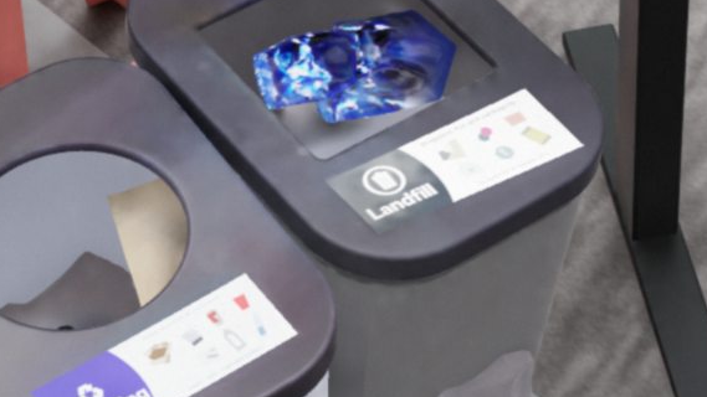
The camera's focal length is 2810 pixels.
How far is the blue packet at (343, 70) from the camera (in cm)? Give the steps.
Physical size ~ 18.3 cm
Edge pixels: (257, 85), (454, 52)
Size in the image = sqrt((454 - 257)**2 + (85 - 52)**2) = 200 px
Depth = focal length * physical size / size in the image = 2810 * 18.3 / 200 = 257.1 cm
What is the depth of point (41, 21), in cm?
323.6
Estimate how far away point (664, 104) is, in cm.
281.0
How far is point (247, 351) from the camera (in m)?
2.232
